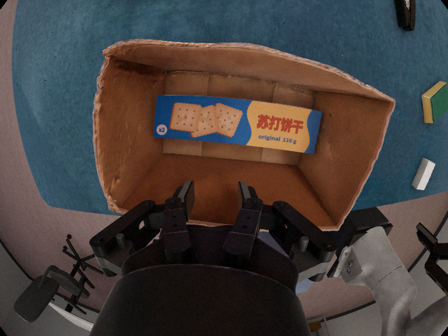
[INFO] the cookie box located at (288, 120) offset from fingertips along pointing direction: 0.077 meters
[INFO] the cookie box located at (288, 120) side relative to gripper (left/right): right
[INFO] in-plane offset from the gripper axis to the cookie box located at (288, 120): 0.090 meters to the right and 0.063 meters up
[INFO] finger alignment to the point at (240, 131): 0.028 meters to the right and 0.046 meters up
